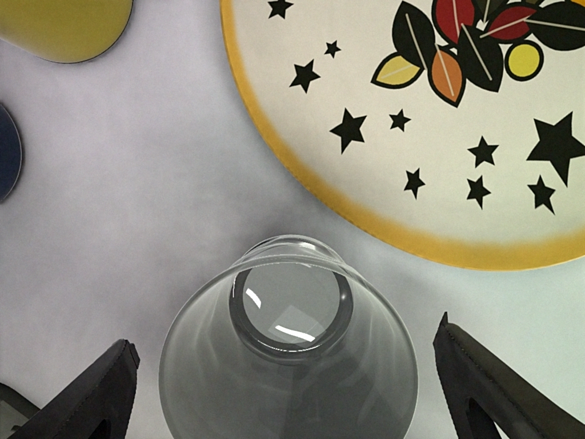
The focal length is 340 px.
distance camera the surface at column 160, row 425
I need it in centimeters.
roughly 17.9 cm
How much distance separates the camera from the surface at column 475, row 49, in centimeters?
roughly 15.1 cm
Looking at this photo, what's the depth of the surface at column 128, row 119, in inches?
roughly 6.4 in
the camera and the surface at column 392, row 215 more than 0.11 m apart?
yes
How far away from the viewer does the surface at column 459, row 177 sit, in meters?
roughly 0.156 m
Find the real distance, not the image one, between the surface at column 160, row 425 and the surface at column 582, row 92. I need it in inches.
roughly 10.3 in
